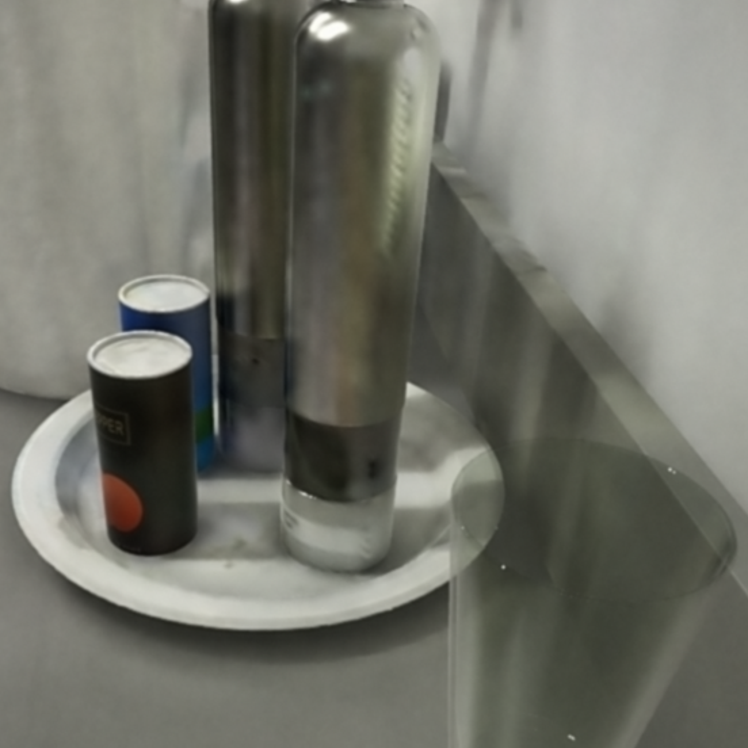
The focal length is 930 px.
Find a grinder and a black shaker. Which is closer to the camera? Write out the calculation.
Grinder: at (374, 69), depth ~ 28.7 cm
Black shaker: at (134, 451), depth ~ 37.5 cm
Depths: 28.7 < 37.5
Answer: grinder
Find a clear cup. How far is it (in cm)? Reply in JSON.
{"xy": [595, 527], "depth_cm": 29.3}
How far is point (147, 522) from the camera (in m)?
0.395
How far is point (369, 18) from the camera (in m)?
0.286
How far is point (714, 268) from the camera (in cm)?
30.4
